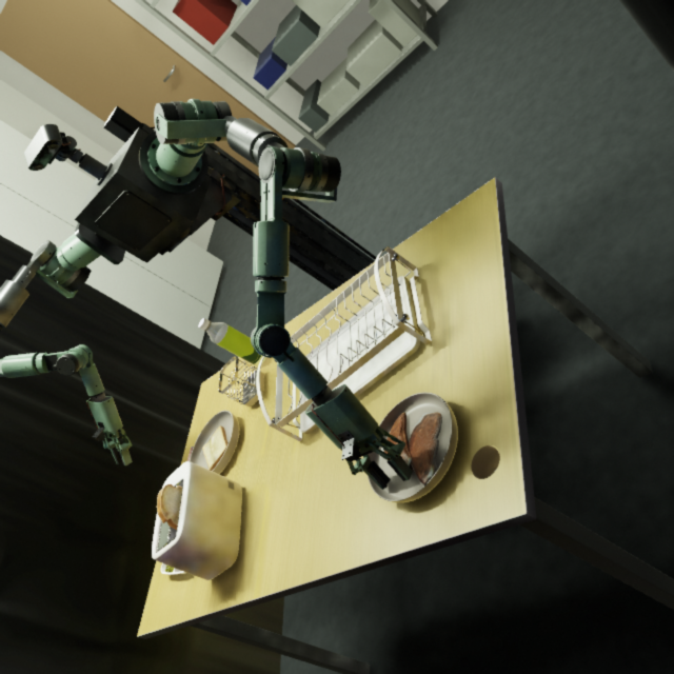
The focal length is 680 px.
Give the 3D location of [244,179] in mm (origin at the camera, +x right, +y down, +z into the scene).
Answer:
(-276, -472, 2043)

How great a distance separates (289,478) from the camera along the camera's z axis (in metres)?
1.563

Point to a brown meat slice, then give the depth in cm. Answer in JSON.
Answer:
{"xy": [419, 450], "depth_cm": 123.0}

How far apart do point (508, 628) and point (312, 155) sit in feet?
4.386

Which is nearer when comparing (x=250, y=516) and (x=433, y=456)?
(x=433, y=456)

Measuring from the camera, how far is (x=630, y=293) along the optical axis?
203.0 cm

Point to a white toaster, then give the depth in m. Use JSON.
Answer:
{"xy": [184, 549], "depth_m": 1.489}

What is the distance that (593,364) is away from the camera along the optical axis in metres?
2.006

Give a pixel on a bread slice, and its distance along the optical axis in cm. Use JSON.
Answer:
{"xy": [167, 500], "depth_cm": 152.8}

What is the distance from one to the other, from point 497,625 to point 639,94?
1.862m

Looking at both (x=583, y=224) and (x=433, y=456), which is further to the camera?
(x=583, y=224)

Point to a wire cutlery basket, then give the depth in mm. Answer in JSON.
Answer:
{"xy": [252, 396], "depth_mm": 1884}

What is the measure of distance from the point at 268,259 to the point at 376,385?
0.438 metres

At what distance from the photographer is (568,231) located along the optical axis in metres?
2.370

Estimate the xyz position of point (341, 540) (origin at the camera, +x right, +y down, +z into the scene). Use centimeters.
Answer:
(0.9, 39.3, 131.3)

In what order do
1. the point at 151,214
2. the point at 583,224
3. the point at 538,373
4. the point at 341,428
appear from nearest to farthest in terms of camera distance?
the point at 341,428 → the point at 151,214 → the point at 538,373 → the point at 583,224

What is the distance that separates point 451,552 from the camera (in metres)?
2.074

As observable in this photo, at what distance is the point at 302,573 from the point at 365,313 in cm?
58.0

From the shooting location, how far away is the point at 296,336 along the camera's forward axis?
1708 millimetres

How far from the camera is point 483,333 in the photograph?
1.288m

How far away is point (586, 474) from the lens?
6.056ft

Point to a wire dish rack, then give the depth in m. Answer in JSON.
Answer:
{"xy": [404, 318], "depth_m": 1.368}
